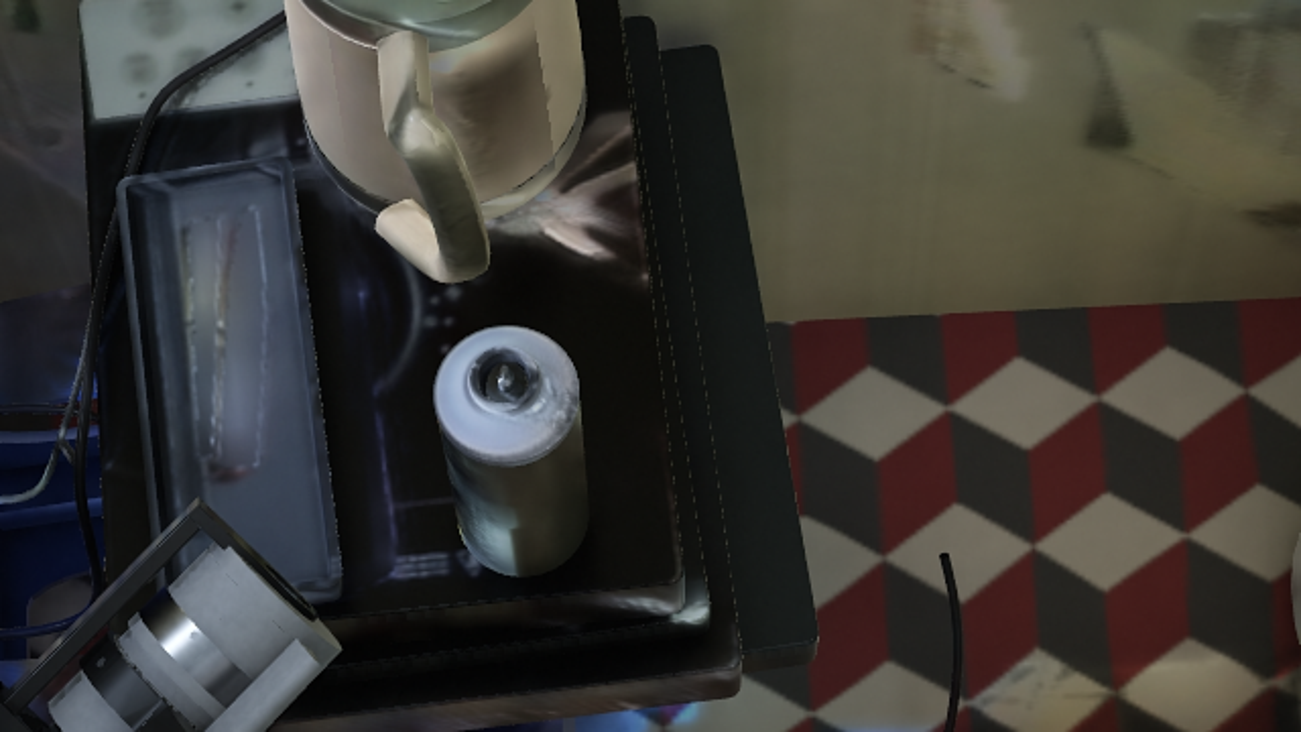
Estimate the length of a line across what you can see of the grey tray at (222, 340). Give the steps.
Actual size ~ 9.6 cm
Edge pixels: (138, 398), (318, 377)
Size in the image = sqrt((318 - 138)**2 + (398 - 377)**2) = 181 px
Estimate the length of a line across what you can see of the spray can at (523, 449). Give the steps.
Actual size ~ 6.9 cm
Edge pixels: (445, 456), (583, 445)
Size in the image = sqrt((583 - 445)**2 + (456 - 445)**2) = 138 px
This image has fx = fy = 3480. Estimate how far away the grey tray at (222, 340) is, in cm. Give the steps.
Depth = focal length * actual size / size in the image = 3480 * 9.6 / 181 = 184.6 cm
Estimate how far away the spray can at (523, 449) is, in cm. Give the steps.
Depth = focal length * actual size / size in the image = 3480 * 6.9 / 138 = 174.0 cm
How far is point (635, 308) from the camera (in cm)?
189.2
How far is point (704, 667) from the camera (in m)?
1.905
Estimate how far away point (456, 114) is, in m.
1.788
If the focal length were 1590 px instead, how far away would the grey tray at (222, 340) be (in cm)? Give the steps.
Depth = focal length * actual size / size in the image = 1590 * 9.6 / 181 = 84.3 cm
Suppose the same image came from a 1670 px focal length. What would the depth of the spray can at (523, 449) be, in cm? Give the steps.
Depth = focal length * actual size / size in the image = 1670 * 6.9 / 138 = 83.5 cm
